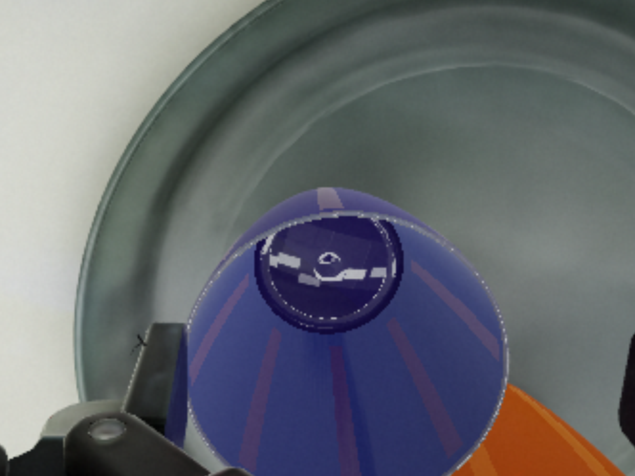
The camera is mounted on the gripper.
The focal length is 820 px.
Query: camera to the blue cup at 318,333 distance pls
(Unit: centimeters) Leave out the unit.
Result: 27.3
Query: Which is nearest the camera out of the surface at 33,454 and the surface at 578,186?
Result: surface at 33,454
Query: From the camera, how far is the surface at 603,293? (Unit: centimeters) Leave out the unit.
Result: 27.8
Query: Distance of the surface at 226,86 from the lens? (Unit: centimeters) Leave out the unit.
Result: 23.7
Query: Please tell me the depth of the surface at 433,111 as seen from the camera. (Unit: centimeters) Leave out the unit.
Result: 25.7
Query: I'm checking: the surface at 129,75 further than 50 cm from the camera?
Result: no
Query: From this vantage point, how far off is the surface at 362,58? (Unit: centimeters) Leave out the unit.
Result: 25.0
